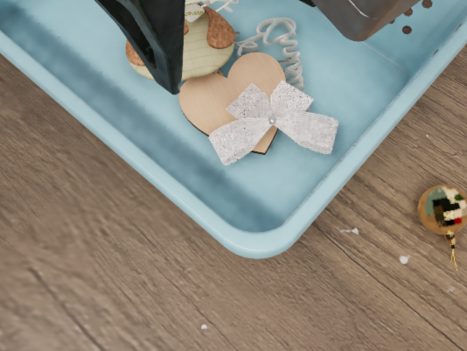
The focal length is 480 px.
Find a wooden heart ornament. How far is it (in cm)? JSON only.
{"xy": [203, 111], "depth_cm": 32.5}
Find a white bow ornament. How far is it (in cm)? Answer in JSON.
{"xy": [316, 134], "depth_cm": 30.1}
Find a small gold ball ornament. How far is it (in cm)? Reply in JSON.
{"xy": [449, 203], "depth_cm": 27.9}
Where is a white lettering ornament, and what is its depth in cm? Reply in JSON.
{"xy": [247, 45], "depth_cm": 35.2}
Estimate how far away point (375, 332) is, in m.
0.28
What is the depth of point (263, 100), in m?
0.32
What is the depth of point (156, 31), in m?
0.17
